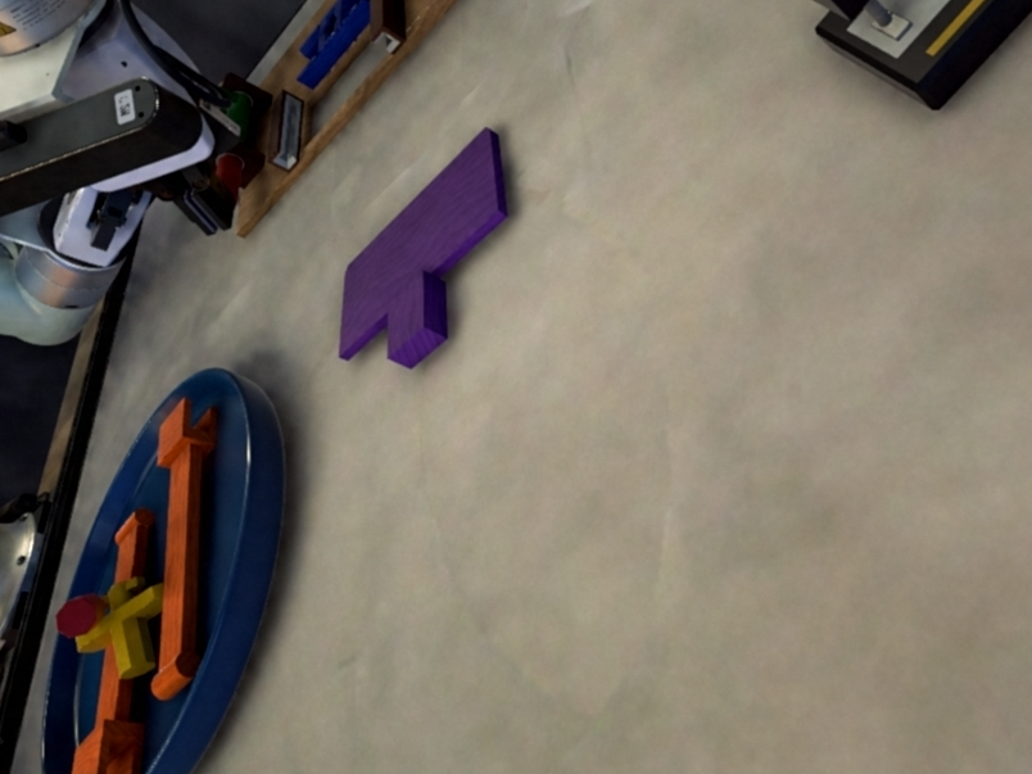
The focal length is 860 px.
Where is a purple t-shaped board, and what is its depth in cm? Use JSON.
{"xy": [407, 284], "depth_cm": 41.1}
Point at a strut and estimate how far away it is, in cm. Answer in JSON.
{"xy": [184, 448], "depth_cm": 51.8}
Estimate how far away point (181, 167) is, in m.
0.561
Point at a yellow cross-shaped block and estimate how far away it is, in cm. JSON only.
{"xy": [137, 609], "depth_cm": 46.7}
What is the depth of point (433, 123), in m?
0.490
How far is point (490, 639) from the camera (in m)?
0.299
